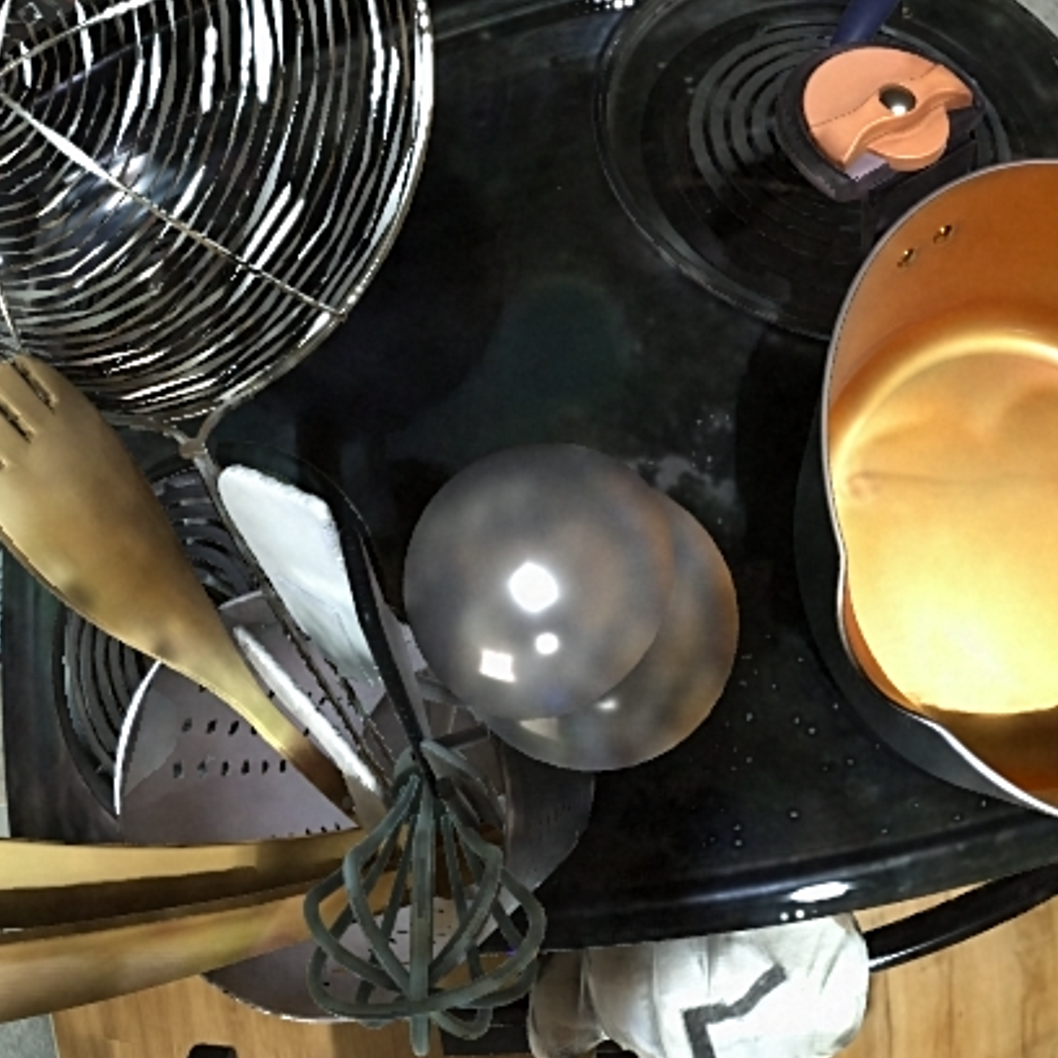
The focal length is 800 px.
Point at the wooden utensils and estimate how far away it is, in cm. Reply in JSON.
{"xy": [97, 960], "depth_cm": 16.8}
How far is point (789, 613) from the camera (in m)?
0.338
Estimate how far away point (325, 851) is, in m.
0.249
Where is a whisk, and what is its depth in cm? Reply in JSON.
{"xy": [423, 1002], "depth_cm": 13.6}
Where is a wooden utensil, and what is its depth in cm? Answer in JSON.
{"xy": [53, 496], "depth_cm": 15.8}
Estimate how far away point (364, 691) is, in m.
0.365
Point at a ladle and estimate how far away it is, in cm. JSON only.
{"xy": [512, 556], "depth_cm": 14.6}
